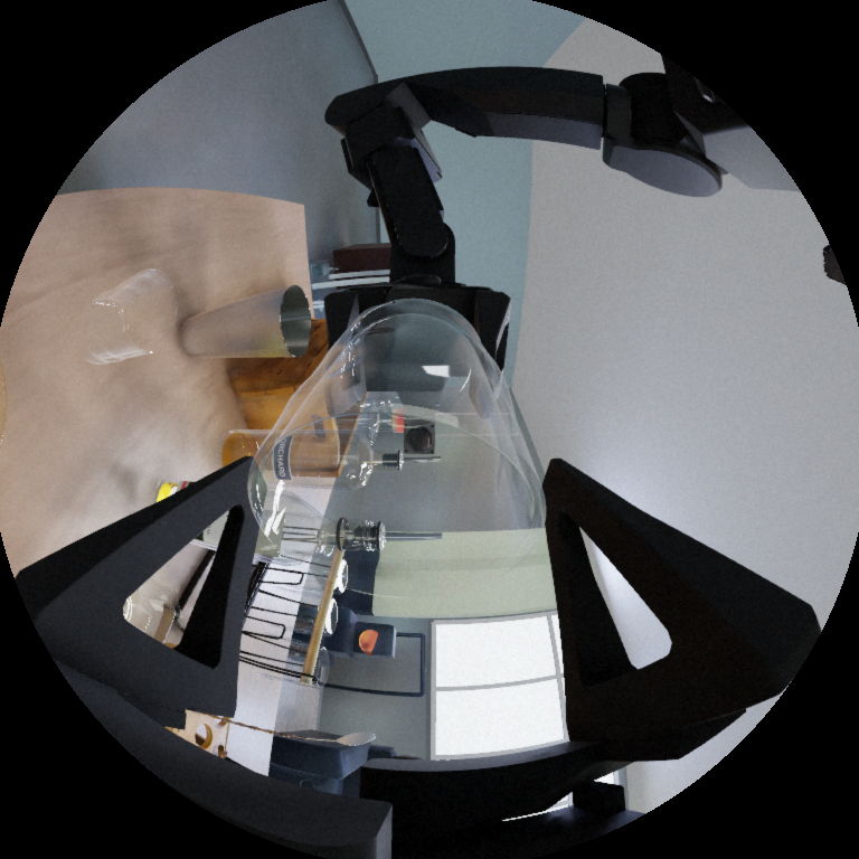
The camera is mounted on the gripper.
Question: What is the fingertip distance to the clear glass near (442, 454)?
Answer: About 4.0 cm

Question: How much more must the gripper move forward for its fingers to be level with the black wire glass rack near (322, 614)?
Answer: About 6.1 cm

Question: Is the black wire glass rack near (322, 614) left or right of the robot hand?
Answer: Left

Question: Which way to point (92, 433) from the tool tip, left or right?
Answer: Left

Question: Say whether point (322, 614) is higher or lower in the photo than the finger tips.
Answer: Lower

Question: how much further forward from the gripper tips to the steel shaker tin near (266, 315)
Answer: About 21.7 cm

